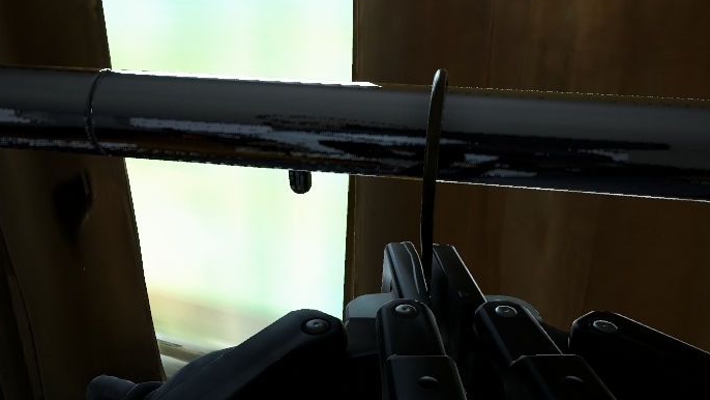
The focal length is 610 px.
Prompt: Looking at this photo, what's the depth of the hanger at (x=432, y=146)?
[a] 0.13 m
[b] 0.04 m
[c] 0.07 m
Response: [a] 0.13 m

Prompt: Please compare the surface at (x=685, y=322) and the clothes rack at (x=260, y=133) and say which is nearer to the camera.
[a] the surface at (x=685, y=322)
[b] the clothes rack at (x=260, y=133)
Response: [b] the clothes rack at (x=260, y=133)

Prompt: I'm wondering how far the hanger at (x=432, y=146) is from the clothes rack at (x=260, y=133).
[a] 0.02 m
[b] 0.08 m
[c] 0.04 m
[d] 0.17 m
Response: [c] 0.04 m

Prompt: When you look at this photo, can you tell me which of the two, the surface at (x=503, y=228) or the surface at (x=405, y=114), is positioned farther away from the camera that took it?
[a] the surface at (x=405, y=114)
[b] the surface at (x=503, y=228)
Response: [b] the surface at (x=503, y=228)

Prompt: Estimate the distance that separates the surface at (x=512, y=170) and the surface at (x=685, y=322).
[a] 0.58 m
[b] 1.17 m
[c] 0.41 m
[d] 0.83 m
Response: [d] 0.83 m

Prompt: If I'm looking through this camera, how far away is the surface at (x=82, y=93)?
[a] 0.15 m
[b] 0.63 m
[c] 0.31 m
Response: [a] 0.15 m

